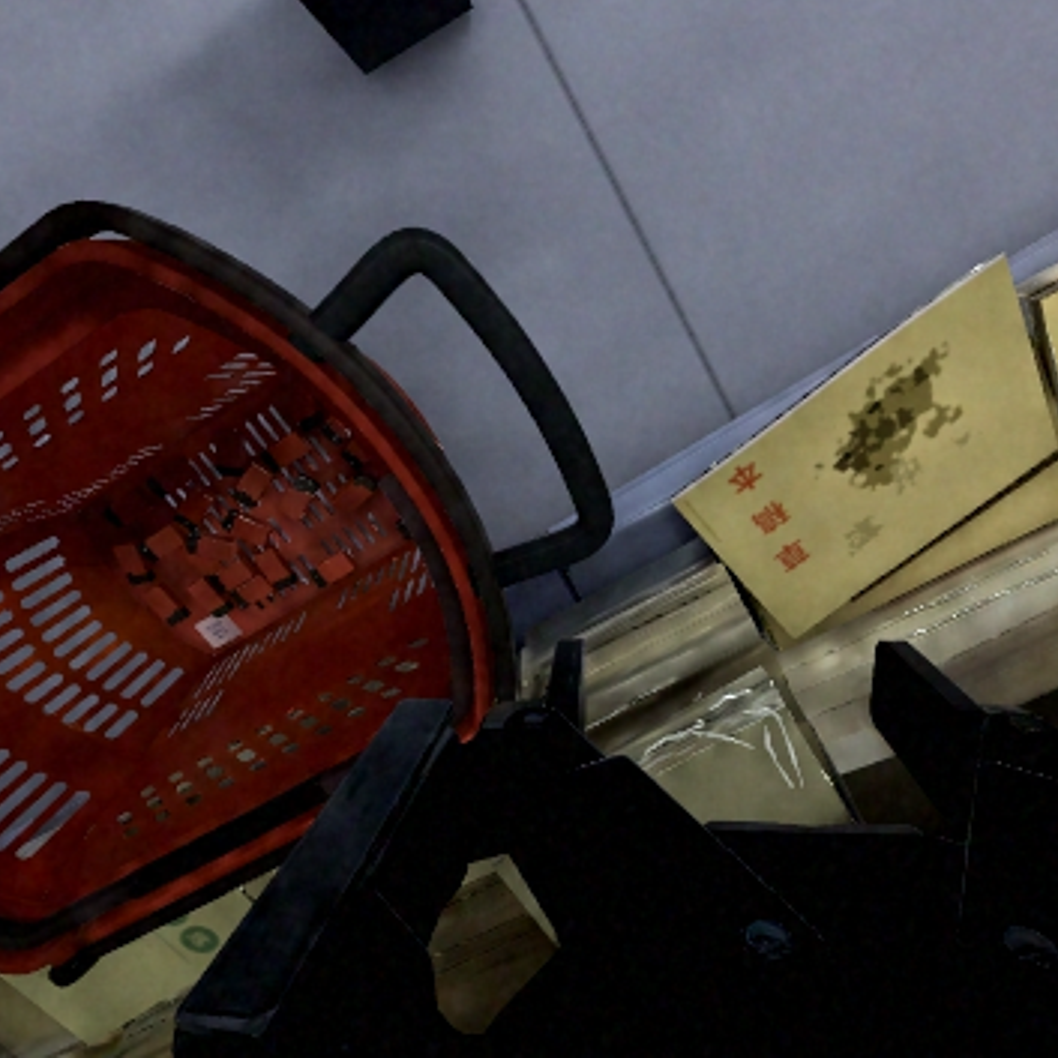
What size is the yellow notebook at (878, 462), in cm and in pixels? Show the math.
Real size: about 26.3 cm
Endpoints: (731, 570), (1033, 351)
Size in pixels = sqrt((1033 - 731)^2 + (570 - 351)^2) = 373 px
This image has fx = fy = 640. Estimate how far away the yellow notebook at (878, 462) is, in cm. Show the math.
Depth = focal length * real size / size in pixels = 640 * 26.3 / 373 = 45.1 cm
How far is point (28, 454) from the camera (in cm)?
41.3
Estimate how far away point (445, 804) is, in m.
0.105
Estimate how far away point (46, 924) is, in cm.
42.4
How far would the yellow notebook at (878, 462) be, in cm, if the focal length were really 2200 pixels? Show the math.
Depth = focal length * real size / size in pixels = 2200 * 26.3 / 373 = 155.1 cm
